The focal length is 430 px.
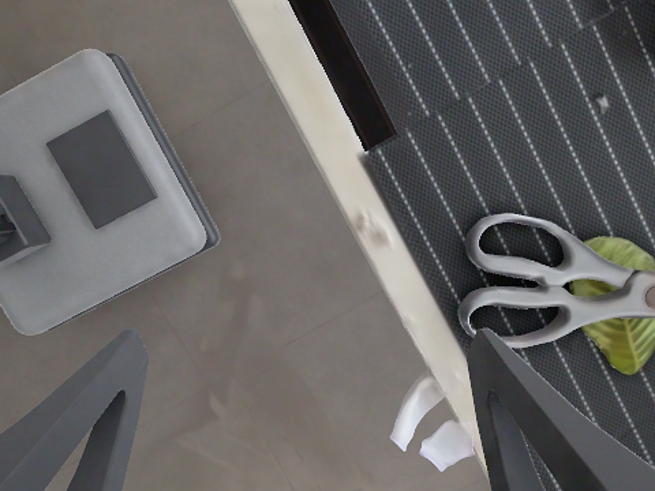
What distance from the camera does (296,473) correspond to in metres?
1.183

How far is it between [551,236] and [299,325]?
0.915 metres

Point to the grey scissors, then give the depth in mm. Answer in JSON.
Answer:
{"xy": [631, 292], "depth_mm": 252}

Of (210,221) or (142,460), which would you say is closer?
(210,221)

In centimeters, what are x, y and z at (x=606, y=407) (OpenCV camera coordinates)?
(17.8, 10.4, 28.0)

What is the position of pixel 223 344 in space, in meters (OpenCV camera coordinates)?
(-0.278, 0.262, 1.129)

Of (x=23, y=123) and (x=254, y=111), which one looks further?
(x=254, y=111)

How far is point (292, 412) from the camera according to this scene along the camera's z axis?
115.9cm

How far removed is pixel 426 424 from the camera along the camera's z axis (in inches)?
46.26

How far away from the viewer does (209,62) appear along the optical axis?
103.6 centimetres

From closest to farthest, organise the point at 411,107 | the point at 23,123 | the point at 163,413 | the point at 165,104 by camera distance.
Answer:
1. the point at 411,107
2. the point at 23,123
3. the point at 165,104
4. the point at 163,413

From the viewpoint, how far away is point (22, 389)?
3.697 feet

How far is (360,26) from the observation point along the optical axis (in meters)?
0.245

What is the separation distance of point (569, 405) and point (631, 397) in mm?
253

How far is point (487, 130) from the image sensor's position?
0.837 feet

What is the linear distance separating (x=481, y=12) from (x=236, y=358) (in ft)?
3.416

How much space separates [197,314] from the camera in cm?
111.6

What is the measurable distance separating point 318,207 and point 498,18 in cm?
85.2
